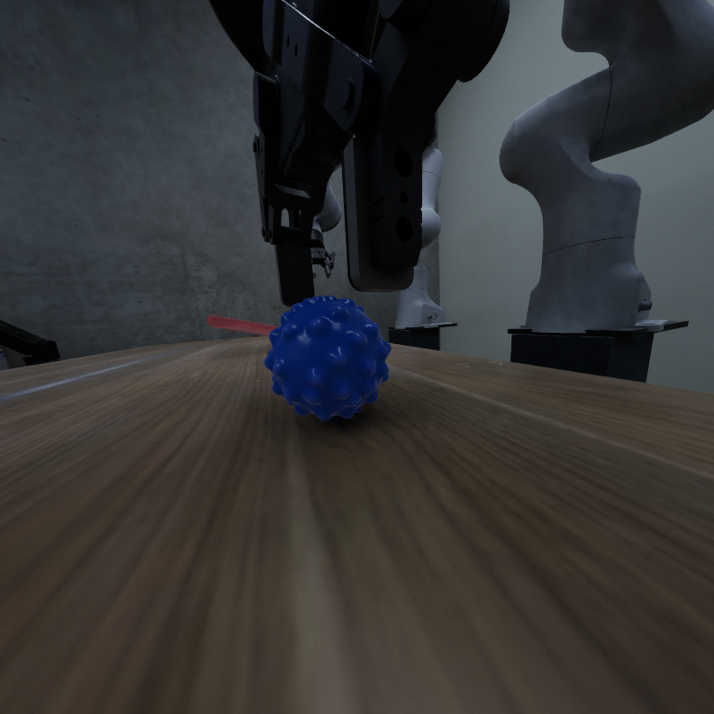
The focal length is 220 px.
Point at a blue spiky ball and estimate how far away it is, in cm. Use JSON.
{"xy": [333, 368], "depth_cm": 8.3}
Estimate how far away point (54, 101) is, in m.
0.792
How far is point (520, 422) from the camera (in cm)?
9.6
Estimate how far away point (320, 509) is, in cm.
5.9
